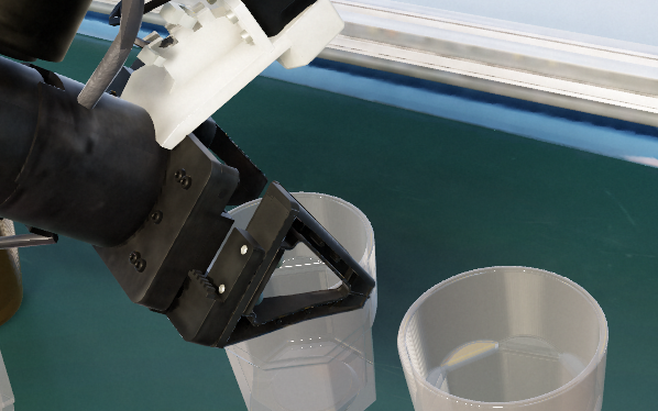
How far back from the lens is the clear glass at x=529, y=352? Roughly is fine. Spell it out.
Twenty-three inches
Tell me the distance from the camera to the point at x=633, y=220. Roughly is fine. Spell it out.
Twenty-eight inches
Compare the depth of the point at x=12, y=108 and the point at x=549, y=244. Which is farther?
The point at x=549, y=244
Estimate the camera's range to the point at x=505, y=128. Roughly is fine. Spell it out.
Thirty-two inches
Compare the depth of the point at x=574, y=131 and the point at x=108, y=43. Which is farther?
The point at x=108, y=43
